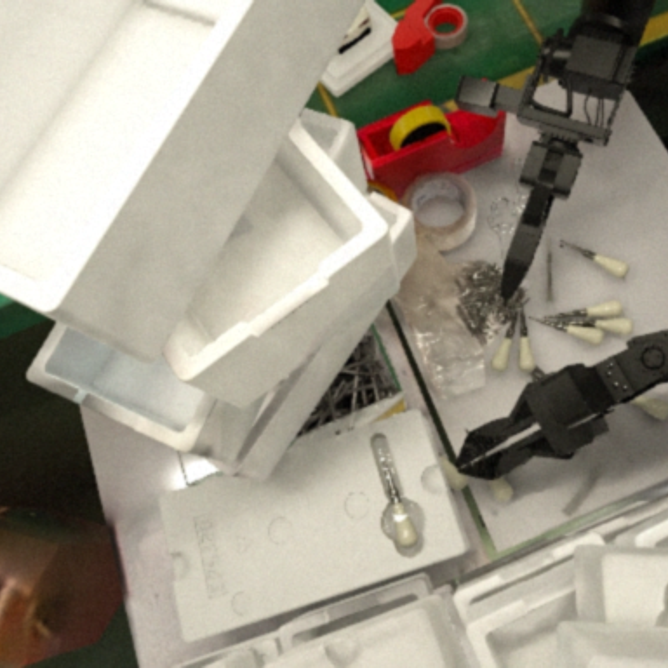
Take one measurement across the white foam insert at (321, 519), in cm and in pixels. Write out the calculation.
True span ≈ 33.2 cm
Edges: (173, 569), (446, 478)
Span in the image = √((446 − 173)² + (569 − 478)²) = 288 px
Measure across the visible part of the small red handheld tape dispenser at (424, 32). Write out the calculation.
True span ≈ 8.4 cm
Edges: (409, 7), (434, 49)
Span in the image = √((434 − 409)² + (49 − 7)²) = 49 px
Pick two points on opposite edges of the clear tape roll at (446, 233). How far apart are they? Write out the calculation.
True span ≈ 11.1 cm
Edges: (425, 174), (460, 244)
Span in the image = √((460 − 425)² + (244 − 174)²) = 78 px
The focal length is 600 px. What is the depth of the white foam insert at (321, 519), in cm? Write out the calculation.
Distance from the camera = focal length × true span / span in the image = 600 × 33.2 / 288 = 69.2 cm
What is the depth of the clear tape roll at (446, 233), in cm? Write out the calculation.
Distance from the camera = focal length × true span / span in the image = 600 × 11.1 / 78 = 85.4 cm
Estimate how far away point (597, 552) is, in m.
0.450
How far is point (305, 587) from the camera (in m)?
0.651
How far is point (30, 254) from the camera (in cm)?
39.8
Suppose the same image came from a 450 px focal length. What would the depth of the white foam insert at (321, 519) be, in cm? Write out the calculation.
Distance from the camera = focal length × true span / span in the image = 450 × 33.2 / 288 = 51.9 cm
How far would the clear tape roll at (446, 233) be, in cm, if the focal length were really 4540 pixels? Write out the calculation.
Distance from the camera = focal length × true span / span in the image = 4540 × 11.1 / 78 = 646.1 cm
